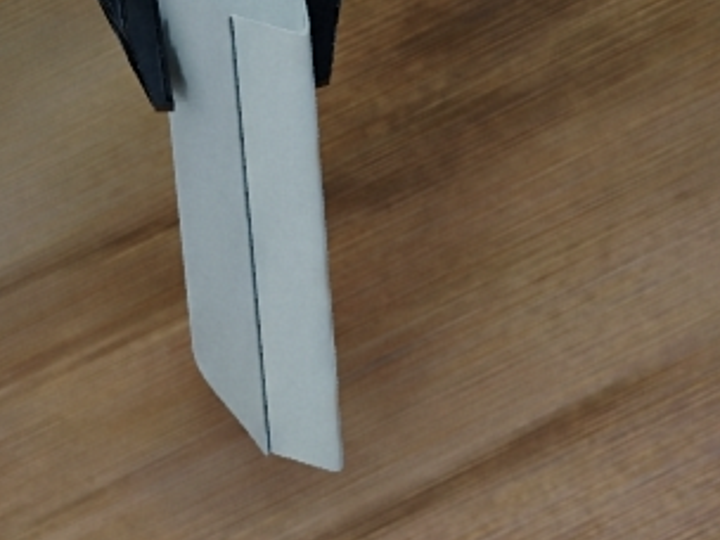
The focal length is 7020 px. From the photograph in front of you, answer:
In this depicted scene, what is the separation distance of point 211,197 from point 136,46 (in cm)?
5.1

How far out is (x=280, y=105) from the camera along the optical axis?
5.624 feet

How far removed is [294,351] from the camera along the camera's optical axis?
1785 mm

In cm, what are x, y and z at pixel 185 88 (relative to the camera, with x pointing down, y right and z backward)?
(-4.5, -4.3, -174.7)

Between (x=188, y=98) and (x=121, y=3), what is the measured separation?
0.030 m

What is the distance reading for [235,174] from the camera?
5.715 feet

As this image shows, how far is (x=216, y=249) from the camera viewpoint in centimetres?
178.2

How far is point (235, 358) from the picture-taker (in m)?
1.808

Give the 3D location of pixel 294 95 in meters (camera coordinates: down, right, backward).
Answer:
(-0.042, -0.016, -1.709)

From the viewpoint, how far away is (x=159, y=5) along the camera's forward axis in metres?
1.742

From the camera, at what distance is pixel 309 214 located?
1.741 meters

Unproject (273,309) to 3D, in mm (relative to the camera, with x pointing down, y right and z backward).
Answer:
(10, -22, -1775)

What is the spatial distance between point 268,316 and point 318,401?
3.1cm

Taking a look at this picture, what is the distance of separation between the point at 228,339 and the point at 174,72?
88 mm

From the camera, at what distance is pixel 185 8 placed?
172.0cm

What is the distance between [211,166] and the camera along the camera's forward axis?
175.7 centimetres
